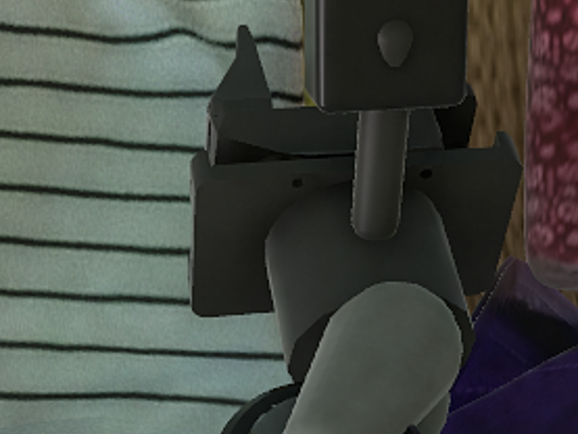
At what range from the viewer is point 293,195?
17.07 inches

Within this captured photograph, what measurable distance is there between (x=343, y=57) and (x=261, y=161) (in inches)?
2.90

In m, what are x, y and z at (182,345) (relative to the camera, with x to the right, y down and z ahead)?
(-0.039, 0.047, 0.522)

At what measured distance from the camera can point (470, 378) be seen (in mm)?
514

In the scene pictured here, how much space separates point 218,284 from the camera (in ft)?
1.50

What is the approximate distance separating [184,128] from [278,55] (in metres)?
0.04

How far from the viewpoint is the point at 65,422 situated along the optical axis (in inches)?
20.86

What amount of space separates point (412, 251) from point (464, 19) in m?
0.07

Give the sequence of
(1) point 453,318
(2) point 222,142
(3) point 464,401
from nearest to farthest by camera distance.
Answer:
(1) point 453,318 → (2) point 222,142 → (3) point 464,401

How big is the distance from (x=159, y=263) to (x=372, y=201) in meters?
0.14

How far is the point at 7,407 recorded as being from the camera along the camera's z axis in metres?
0.53

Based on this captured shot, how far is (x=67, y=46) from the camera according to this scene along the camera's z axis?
0.54m

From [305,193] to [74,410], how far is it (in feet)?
0.49

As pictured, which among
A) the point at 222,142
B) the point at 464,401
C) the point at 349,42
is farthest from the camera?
the point at 464,401

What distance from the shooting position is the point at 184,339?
52.1cm

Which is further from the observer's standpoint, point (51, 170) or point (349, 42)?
point (51, 170)

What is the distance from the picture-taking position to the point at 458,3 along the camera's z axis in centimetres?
37.9

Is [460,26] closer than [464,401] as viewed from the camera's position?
Yes

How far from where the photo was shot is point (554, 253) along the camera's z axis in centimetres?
51.3

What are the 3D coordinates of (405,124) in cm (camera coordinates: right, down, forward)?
(3.2, -2.6, 39.6)

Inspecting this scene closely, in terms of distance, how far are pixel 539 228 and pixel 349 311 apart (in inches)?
5.78

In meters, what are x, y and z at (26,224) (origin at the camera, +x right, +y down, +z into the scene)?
(-0.098, 0.003, 0.535)

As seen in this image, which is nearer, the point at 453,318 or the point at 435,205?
the point at 453,318
